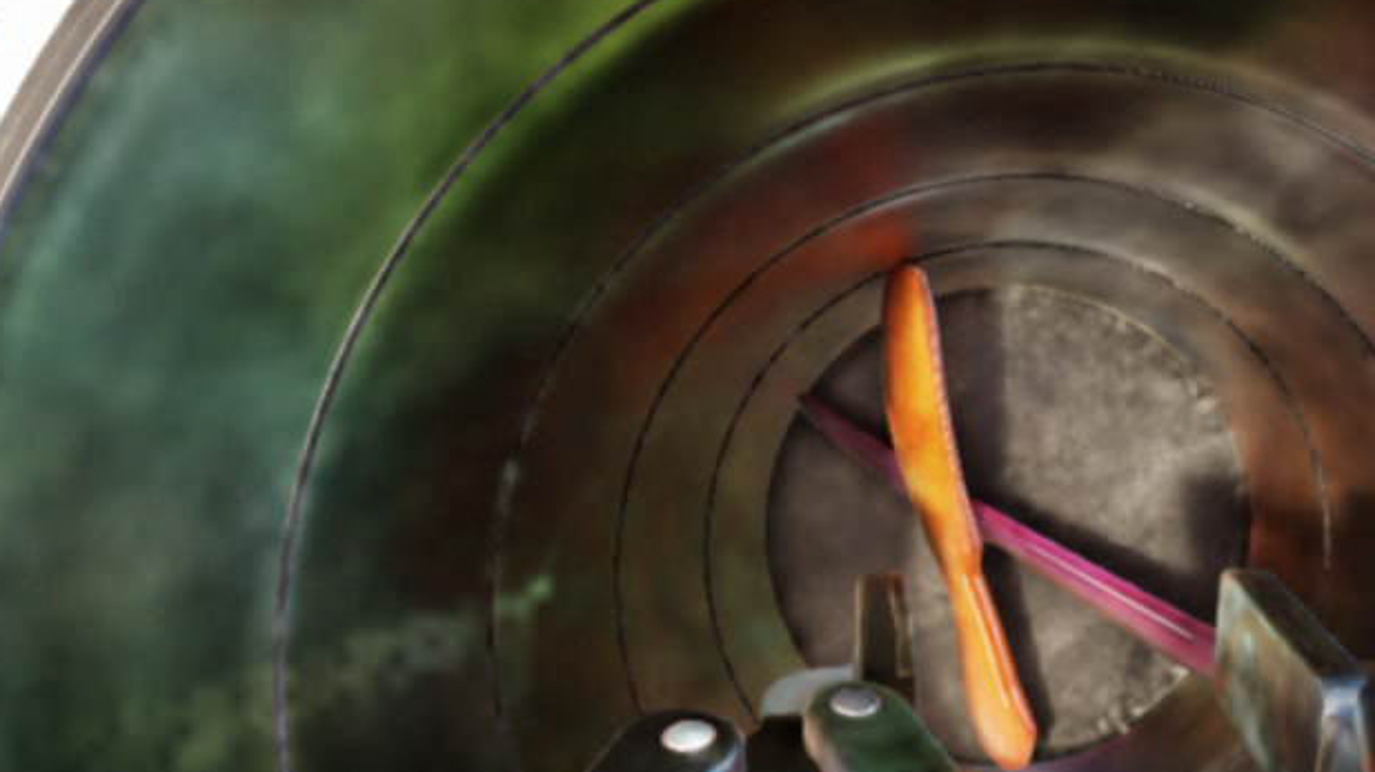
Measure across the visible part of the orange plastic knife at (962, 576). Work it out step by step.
True span: about 17.2 cm
Opposite edges: (889, 273), (1009, 769)
Span in pixels = sqrt((1009 - 889)^2 + (769 - 273)^2) = 510 px
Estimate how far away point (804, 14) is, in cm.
17.3
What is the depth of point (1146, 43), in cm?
19.2
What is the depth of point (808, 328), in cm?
32.1
